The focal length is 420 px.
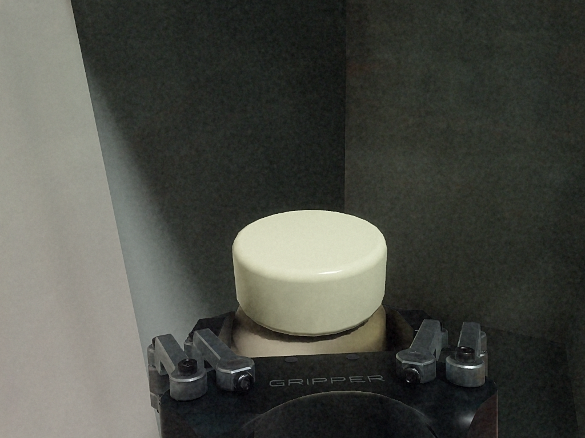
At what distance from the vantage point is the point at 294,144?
1.831 ft

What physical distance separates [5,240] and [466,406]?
7.62 inches

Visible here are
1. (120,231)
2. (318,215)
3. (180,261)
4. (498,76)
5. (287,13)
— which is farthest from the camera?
(498,76)

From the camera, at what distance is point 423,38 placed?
2.053 ft

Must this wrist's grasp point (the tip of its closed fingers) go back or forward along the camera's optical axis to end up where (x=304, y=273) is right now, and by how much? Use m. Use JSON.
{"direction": "back", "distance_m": 0.068}

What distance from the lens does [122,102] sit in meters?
0.302

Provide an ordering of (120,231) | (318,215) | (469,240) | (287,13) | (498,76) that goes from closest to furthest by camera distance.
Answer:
(318,215) < (120,231) < (287,13) < (498,76) < (469,240)

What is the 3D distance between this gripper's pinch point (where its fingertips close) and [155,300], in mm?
179

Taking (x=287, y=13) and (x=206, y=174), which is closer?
(x=206, y=174)

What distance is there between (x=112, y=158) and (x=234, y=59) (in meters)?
0.177

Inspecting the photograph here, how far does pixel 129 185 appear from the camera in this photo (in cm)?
31.7

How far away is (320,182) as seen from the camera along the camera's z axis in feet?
2.157

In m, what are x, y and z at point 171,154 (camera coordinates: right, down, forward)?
(-0.102, -0.054, 0.353)

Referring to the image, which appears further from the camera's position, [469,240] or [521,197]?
[469,240]

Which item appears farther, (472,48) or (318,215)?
(472,48)

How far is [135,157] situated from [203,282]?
5.95 inches

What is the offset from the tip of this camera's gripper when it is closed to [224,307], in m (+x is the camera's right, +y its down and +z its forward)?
(-0.082, 0.046, 0.225)

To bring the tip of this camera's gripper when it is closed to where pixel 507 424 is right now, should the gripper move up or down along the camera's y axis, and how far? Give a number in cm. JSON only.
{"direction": "down", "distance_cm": 21.4}

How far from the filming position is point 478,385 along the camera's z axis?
0.370 ft

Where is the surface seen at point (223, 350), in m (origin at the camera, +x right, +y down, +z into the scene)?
(-0.021, 0.041, 0.131)

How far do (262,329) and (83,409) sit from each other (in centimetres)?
13.7

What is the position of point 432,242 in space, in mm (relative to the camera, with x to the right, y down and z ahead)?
(242, 40, 725)

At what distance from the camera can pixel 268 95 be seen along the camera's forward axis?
482mm

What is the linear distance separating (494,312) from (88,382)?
0.664m

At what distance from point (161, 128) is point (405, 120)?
0.451 m

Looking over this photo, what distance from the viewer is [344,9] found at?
2.136ft

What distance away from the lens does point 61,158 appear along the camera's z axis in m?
0.227
